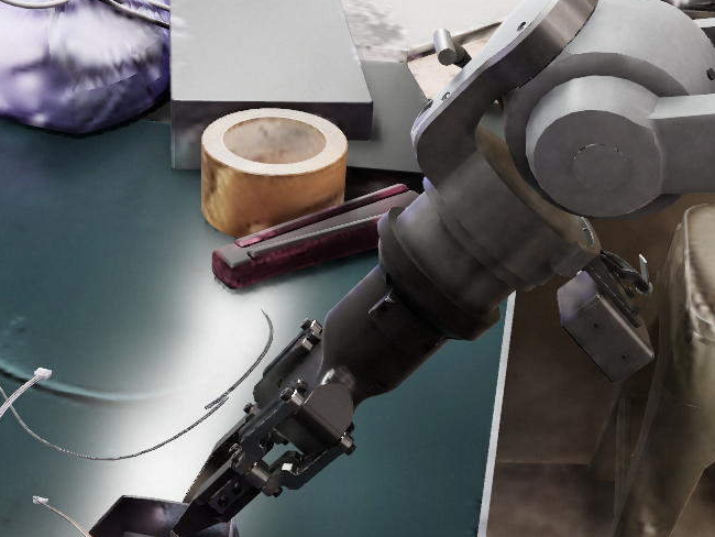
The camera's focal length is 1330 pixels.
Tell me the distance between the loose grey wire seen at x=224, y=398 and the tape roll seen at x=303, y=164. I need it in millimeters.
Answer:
220
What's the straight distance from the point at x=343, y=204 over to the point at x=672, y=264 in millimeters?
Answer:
735
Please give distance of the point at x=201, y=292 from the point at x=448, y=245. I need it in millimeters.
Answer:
377
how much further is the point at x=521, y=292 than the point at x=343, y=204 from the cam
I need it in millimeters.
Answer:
786
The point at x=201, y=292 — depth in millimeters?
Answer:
937
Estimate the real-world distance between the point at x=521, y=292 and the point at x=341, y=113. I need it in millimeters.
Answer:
769
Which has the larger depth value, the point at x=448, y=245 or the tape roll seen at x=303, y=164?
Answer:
tape roll seen at x=303, y=164
